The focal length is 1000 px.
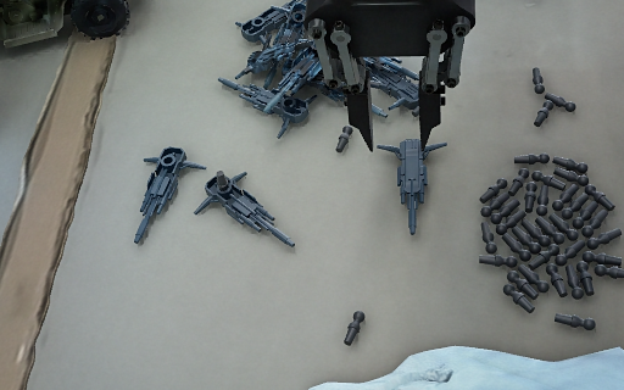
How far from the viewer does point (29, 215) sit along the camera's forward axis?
682mm

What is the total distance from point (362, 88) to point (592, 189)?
16.9cm

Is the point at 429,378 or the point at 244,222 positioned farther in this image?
the point at 244,222

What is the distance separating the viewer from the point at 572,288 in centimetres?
59.3

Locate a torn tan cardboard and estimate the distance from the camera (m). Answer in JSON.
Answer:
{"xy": [26, 232], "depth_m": 0.672}

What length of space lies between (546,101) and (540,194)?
0.267 feet

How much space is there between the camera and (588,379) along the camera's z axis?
1.782 ft

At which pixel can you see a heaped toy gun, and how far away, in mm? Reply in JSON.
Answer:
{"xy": [305, 66], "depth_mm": 703}

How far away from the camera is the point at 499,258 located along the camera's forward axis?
0.609 metres

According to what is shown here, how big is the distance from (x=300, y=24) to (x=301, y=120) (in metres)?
0.093

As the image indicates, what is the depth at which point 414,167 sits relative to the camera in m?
0.657

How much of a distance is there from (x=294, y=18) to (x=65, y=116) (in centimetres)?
18.6

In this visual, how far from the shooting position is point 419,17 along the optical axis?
21.08 inches

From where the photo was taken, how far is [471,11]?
0.532 m

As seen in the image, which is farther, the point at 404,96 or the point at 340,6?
the point at 404,96

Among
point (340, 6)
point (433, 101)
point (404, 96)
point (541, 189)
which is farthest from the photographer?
point (404, 96)

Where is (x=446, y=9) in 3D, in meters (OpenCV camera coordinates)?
(0.071, -0.098, 0.529)

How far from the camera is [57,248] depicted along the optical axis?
2.166 feet

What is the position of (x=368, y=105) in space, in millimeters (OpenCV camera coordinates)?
(34, -53, 596)

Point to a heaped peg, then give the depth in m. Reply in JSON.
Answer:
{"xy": [492, 261], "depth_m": 0.610}
